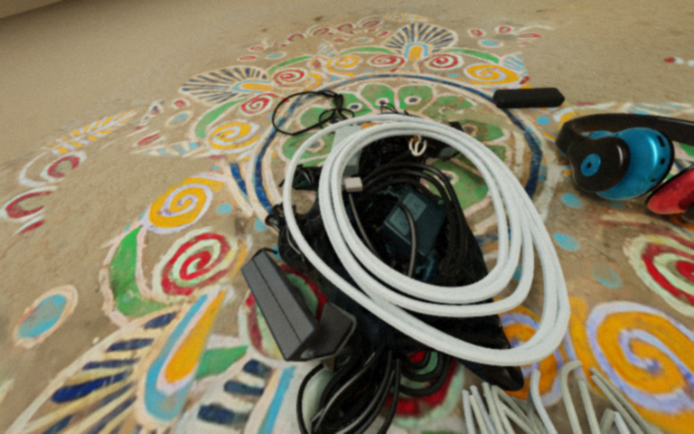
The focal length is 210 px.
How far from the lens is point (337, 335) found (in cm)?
15.7

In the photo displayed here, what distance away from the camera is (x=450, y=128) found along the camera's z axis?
25.8cm

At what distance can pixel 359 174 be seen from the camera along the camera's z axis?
0.23 meters

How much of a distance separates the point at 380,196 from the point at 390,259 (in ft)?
0.23

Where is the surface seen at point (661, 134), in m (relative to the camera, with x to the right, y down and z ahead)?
(0.295, -0.078, 0.199)

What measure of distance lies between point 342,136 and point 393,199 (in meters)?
0.12

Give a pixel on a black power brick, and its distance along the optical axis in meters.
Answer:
(275, 297), 0.167 meters

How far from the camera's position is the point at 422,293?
136 millimetres

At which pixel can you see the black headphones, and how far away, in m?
(606, 174), 0.217 m

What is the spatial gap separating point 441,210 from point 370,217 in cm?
6.4

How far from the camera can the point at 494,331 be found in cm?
17.6

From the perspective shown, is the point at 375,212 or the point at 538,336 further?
the point at 375,212

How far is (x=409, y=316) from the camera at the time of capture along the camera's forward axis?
0.443 ft

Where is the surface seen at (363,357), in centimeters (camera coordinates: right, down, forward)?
(1.3, 10.8, 16.4)

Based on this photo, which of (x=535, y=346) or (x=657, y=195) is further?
(x=657, y=195)

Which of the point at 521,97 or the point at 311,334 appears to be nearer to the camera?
the point at 311,334

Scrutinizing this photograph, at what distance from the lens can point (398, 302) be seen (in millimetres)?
133

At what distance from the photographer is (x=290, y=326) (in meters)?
0.15

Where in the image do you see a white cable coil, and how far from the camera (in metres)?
(386, 307), 0.139 metres

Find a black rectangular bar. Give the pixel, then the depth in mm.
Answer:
(528, 95), 360 mm

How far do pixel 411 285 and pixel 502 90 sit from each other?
0.42 metres
